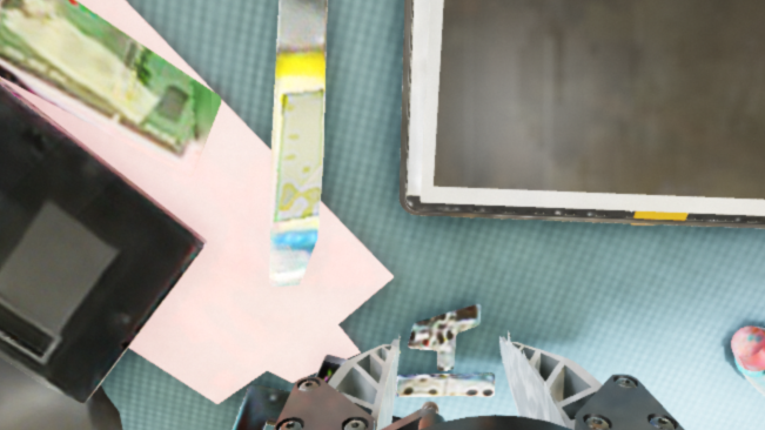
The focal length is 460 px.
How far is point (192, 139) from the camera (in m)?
0.163
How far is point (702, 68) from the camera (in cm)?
14.8
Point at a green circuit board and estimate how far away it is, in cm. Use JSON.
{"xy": [95, 81], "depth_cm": 15.6}
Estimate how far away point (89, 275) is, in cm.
17.1
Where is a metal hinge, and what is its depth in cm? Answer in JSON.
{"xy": [422, 335], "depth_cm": 19.2}
